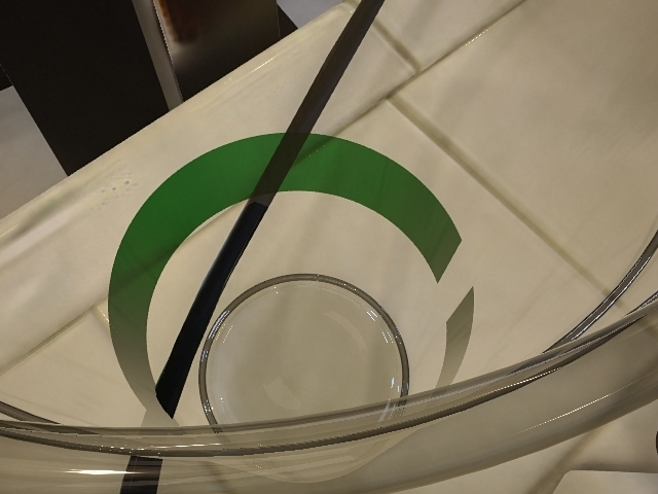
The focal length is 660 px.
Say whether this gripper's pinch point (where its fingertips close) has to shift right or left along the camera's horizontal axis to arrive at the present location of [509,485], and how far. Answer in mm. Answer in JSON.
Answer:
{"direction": "right", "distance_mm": 48}

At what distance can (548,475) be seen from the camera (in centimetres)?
16.4

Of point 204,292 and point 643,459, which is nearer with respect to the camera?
point 204,292

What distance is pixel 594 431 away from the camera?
168mm

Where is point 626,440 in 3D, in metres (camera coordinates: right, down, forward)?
(0.075, 0.049, 0.167)

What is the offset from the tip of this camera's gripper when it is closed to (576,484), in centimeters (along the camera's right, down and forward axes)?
(6.1, 4.7, 6.6)

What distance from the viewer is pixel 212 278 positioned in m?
0.14

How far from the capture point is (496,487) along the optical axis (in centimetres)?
16.2

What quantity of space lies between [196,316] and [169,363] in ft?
0.04

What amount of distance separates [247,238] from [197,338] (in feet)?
0.09

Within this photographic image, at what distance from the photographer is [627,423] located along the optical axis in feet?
0.55

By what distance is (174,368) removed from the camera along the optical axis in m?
0.13

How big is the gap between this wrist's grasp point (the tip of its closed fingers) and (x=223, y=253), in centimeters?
6.2

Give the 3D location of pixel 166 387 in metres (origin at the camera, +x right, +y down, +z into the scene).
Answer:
(-0.031, 0.027, 0.127)

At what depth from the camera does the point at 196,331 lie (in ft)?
0.44

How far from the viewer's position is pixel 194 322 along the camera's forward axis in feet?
0.44

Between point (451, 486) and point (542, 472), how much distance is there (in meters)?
0.02

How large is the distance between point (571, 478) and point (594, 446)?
1.8 cm

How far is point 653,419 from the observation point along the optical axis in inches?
6.65

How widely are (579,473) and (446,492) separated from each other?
31mm

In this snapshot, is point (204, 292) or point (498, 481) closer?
point (204, 292)

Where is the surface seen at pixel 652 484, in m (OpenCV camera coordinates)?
(0.073, 0.053, 0.148)
